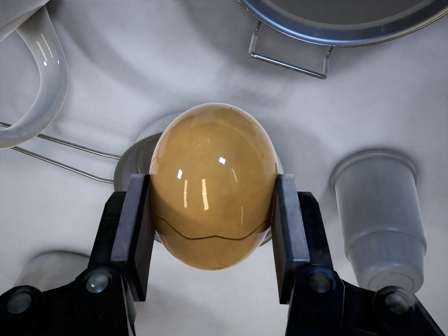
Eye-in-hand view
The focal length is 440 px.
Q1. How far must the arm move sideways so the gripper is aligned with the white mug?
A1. Left 8.4 cm.

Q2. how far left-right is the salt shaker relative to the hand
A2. Right 7.9 cm.

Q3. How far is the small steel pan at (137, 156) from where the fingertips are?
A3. About 12.0 cm.

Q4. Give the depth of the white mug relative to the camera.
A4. About 19.4 cm.

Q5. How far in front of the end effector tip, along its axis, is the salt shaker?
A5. About 3.3 cm.

